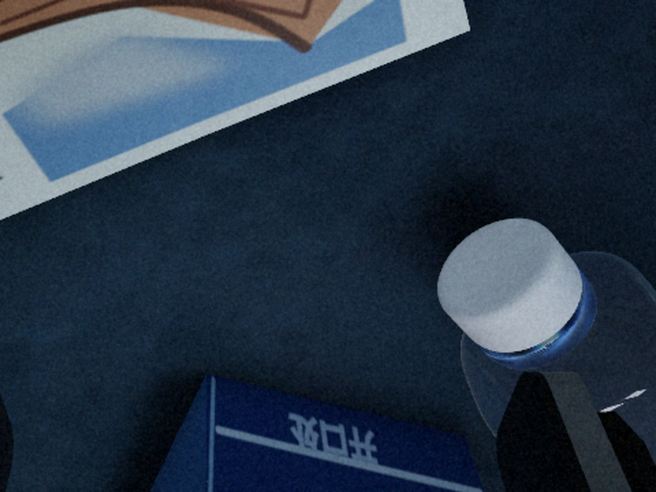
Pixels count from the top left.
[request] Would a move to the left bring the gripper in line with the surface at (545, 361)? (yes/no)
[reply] No
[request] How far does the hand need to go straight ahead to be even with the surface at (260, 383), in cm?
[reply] 8.4 centimeters
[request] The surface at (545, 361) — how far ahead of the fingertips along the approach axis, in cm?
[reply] 4.7 centimeters
